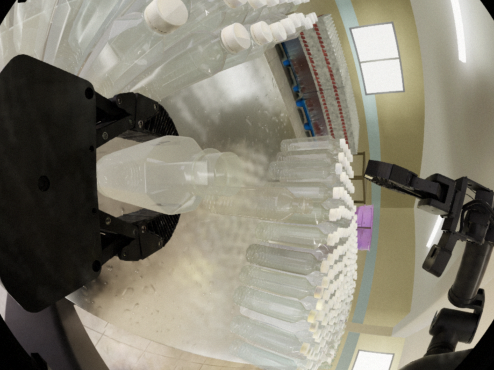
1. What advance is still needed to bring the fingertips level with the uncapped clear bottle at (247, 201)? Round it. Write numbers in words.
seventeen centimetres
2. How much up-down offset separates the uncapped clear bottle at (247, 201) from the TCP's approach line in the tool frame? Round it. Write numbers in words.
five centimetres down
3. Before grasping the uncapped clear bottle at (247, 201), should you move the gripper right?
yep
